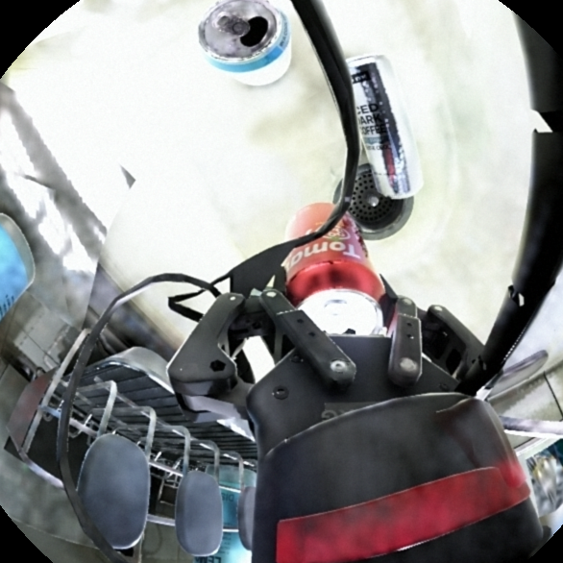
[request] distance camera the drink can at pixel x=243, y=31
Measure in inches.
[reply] Looks like 3.9 in.
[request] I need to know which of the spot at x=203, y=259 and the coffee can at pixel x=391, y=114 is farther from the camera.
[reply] The spot at x=203, y=259, it's more distant.
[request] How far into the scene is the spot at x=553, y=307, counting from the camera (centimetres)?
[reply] Estimated at 12.7 cm.
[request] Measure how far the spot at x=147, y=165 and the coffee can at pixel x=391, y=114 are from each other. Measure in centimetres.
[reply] Somewhere around 23.8 cm.
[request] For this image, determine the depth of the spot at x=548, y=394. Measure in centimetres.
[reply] 16.7 cm or so.
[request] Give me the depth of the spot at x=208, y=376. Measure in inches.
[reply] 2.9 in or so.
